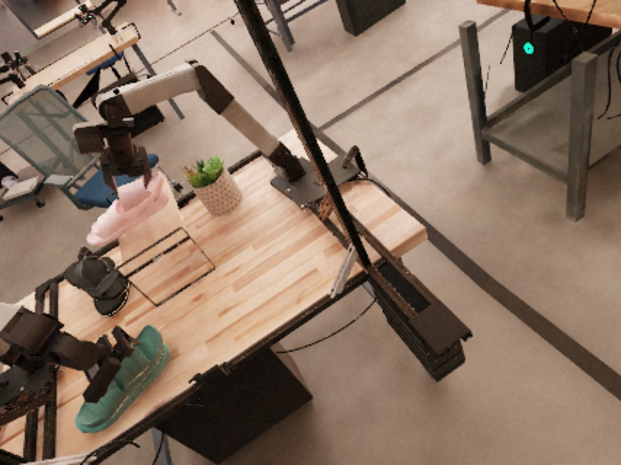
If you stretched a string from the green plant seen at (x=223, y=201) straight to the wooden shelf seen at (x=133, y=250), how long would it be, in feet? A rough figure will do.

1

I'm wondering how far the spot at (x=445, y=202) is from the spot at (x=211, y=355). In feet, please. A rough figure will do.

5

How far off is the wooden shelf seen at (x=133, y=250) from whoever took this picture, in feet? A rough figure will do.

4

